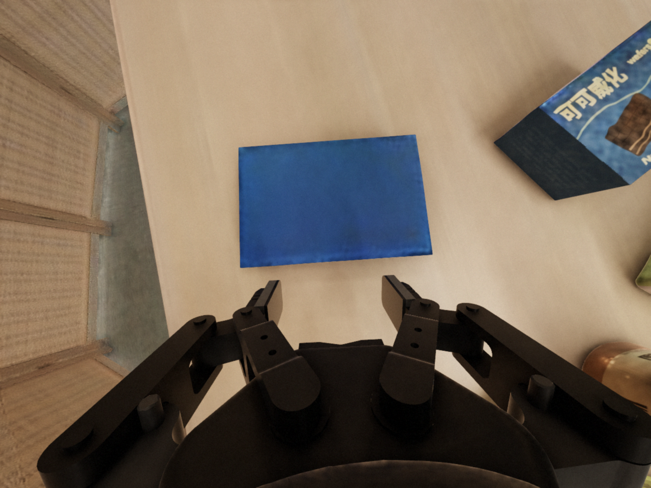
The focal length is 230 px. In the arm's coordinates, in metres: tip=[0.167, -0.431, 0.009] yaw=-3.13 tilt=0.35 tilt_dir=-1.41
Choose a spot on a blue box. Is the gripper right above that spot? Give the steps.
Blue box: at (367, 181)
Where the gripper would land: (333, 284)
Error right in the picture ≈ 0.033 m
Error up in the picture ≈ 0.086 m
Picture right, in the arm's axes = (cos(yaw), sin(yaw)) = (cos(-3.13), sin(-3.13)) = (-1.000, -0.012)
Picture up, in the arm's axes = (-sin(yaw), cos(yaw)) = (0.012, -1.000)
Move = error right · picture right + error up · picture up = 0.033 · (-1.000, -0.012) + 0.086 · (0.012, -1.000) = (-0.032, -0.086) m
Target = tip + move = (0.167, -0.431) + (-0.032, -0.086) = (0.135, -0.517) m
Length of the move = √((-0.032)² + (-0.086)²) = 0.092 m
Lined up (within 0.02 m)? 0.092 ≥ 0.02, so no
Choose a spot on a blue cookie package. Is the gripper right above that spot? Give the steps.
Blue cookie package: at (593, 110)
Where the gripper would land: (333, 284)
Error right in the picture ≈ 0.204 m
Error up in the picture ≈ 0.126 m
Picture right, in the arm's axes = (cos(yaw), sin(yaw)) = (cos(-3.13), sin(-3.13)) = (-1.000, -0.012)
Picture up, in the arm's axes = (-sin(yaw), cos(yaw)) = (0.012, -1.000)
Move = error right · picture right + error up · picture up = 0.204 · (-1.000, -0.012) + 0.126 · (0.012, -1.000) = (-0.202, -0.128) m
Target = tip + move = (0.167, -0.431) + (-0.202, -0.128) = (-0.035, -0.559) m
Length of the move = √((-0.202)² + (-0.128)²) = 0.239 m
Lined up (within 0.02 m)? 0.239 ≥ 0.02, so no
